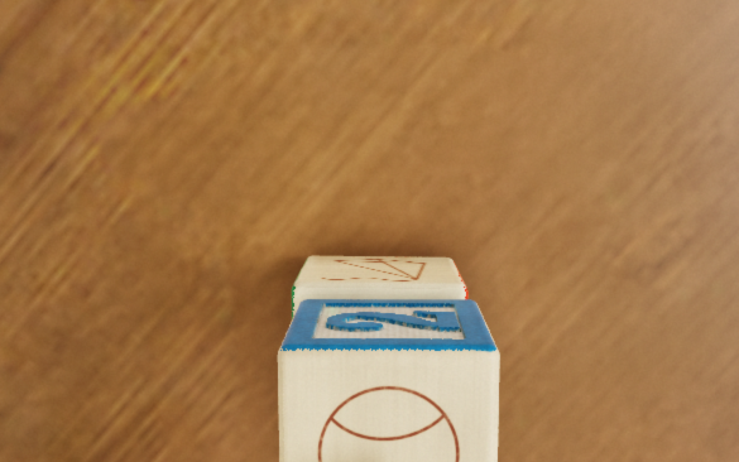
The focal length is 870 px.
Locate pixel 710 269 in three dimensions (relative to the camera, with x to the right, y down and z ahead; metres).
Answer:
(0.070, 0.008, 0.178)

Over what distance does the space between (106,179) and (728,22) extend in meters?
0.13

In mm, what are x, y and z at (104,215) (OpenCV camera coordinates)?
(-54, -3, 178)

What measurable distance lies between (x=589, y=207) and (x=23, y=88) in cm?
11.6

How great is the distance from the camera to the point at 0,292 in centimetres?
18.1

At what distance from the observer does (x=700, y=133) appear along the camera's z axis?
0.17 m

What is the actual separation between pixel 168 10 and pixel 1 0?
3.3 centimetres

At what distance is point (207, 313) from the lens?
0.18m

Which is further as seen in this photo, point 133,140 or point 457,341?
point 133,140

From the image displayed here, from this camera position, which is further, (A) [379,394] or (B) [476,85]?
(B) [476,85]

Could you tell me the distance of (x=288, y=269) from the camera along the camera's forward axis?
179 millimetres

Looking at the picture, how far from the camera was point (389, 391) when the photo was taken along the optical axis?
118 millimetres

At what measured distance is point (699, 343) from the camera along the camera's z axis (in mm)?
180

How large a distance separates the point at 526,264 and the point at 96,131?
9.1 centimetres

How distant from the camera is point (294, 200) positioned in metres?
0.18

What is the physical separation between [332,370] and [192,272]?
7.1 centimetres

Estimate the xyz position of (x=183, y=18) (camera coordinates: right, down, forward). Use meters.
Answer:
(-0.037, -0.042, 0.173)

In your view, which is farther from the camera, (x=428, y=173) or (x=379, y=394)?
(x=428, y=173)

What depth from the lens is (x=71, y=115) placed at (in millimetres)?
176

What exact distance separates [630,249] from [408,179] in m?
0.05

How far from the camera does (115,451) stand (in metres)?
0.18
